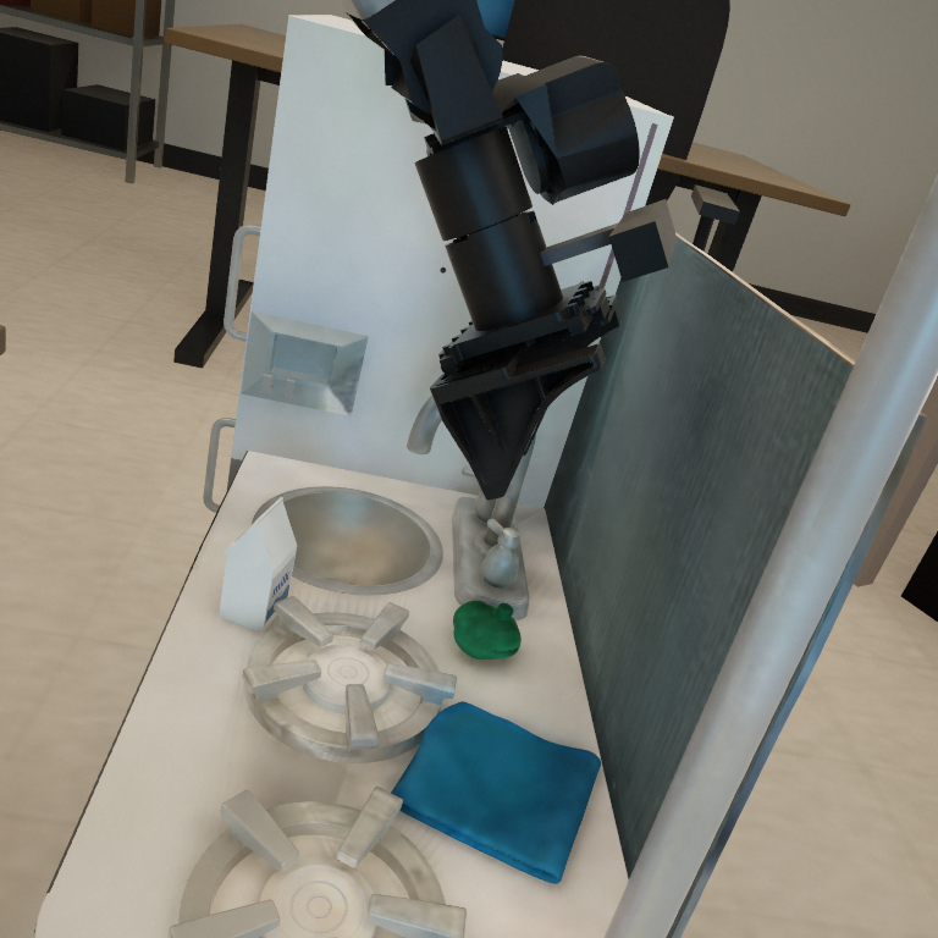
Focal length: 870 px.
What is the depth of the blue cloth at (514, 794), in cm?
51.2
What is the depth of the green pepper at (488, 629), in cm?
62.9
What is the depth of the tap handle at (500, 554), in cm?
69.9
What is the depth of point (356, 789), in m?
0.506
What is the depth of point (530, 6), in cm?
192.7
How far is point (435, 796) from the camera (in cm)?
50.4
